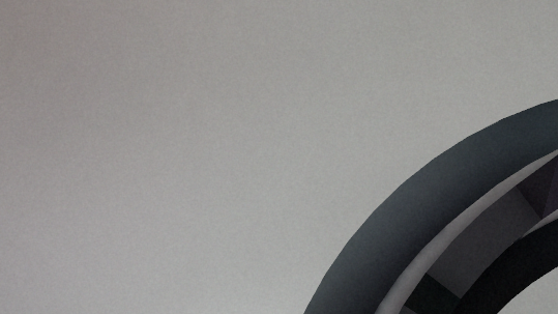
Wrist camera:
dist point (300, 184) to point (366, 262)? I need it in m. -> Around 0.264 m, point to point.
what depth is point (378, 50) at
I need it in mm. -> Its depth is about 430 mm.
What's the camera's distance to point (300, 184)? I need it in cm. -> Maybe 42.2 cm.
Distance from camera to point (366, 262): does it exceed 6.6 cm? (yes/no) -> Yes.
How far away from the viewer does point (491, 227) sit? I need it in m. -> Approximately 0.123 m.
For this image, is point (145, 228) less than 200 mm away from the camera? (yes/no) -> No.
